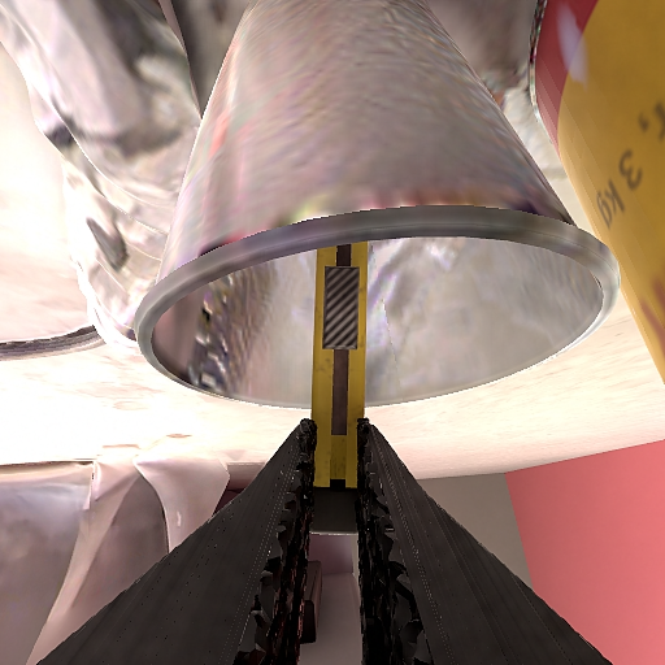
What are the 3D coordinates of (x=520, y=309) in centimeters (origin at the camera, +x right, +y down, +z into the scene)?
(4.7, -0.6, 9.3)

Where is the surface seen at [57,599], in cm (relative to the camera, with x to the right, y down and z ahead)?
(-60.0, 58.3, 81.1)

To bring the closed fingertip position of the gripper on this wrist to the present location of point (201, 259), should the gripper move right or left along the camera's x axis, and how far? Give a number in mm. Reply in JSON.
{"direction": "left", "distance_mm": 17}

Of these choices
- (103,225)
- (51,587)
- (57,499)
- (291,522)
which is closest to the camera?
(291,522)

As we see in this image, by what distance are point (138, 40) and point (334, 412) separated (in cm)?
12.2

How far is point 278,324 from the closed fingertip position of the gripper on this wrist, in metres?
0.043

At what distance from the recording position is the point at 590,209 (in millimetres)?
124

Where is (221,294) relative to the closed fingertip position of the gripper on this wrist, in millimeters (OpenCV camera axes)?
(-33, -39, 7)

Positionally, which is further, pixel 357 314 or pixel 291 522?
pixel 357 314

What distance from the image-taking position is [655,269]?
0.299ft

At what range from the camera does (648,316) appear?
0.328 ft

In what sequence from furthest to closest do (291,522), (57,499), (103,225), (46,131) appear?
(57,499) → (103,225) → (46,131) → (291,522)

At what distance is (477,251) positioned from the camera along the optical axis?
106 mm

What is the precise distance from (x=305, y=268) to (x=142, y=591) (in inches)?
4.22

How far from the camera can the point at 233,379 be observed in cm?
10.2

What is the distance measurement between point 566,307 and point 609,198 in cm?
5.3

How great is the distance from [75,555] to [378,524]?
116.4 centimetres

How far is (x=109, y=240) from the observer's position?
172mm

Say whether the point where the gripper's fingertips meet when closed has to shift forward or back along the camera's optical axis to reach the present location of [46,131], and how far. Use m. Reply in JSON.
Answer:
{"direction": "forward", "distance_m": 0.039}

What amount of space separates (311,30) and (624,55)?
8.1 centimetres

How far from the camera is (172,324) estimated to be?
8.0cm

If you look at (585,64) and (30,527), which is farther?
(30,527)

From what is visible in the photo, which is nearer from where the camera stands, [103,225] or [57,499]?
[103,225]

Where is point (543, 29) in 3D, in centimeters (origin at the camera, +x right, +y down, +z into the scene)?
(7.2, -10.4, 12.7)

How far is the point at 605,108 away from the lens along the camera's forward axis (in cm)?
10.0

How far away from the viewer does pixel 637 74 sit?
89 millimetres

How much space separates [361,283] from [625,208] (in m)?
0.073
